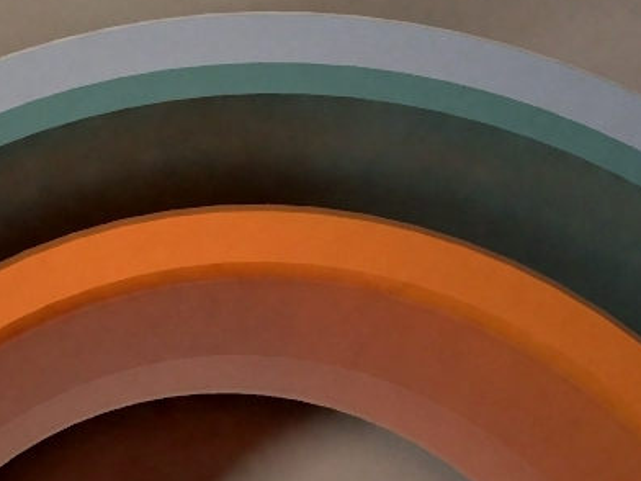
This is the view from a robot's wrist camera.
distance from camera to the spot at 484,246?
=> Roughly 10.4 centimetres.
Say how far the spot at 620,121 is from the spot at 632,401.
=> Roughly 1.7 centimetres.
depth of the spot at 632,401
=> Roughly 9.2 centimetres.
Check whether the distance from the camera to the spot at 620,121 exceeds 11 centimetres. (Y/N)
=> N.
